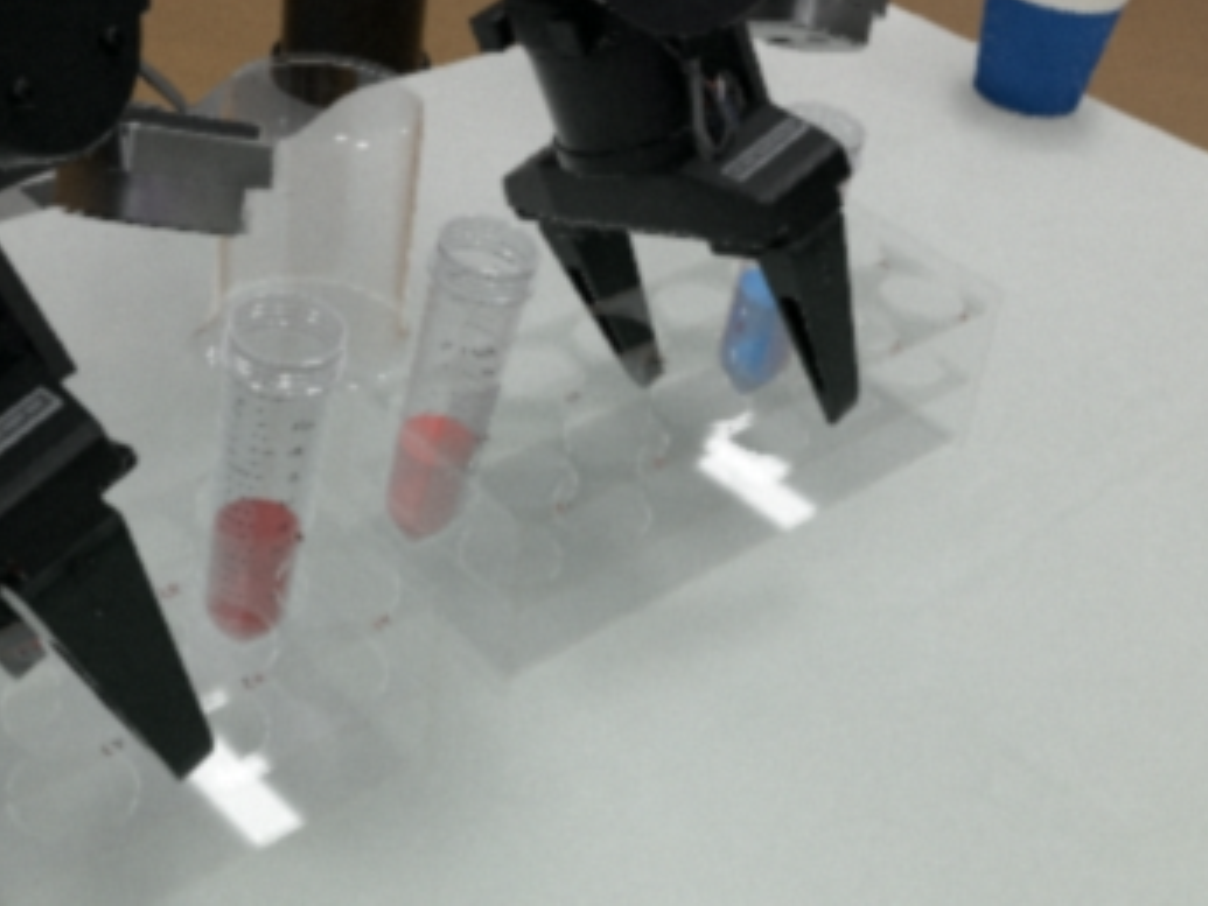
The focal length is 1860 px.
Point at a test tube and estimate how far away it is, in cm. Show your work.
Position in the image: (271, 348)
Endpoints: (268, 537), (289, 290)
Size in pixels = sqrt((289 - 268)^2 + (537 - 290)^2) = 248 px
Real size ≈ 6.5 cm
Distance = focal length * real size / size in pixels = 1860 * 6.5 / 248 = 48.8 cm
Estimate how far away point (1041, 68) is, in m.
0.93
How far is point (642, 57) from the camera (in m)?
0.54
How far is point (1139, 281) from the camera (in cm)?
81.7
